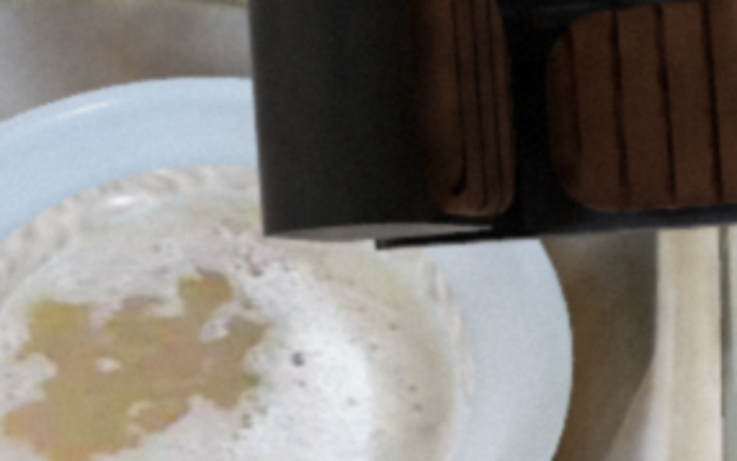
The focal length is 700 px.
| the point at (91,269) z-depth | 47 centimetres |
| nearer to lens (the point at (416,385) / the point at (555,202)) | The point at (555,202) |
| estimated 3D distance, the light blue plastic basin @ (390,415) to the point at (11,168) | 29 centimetres |
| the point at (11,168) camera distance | 45 centimetres |
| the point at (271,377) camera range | 43 centimetres |
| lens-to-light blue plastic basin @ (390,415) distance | 42 centimetres |
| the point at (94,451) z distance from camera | 37 centimetres |
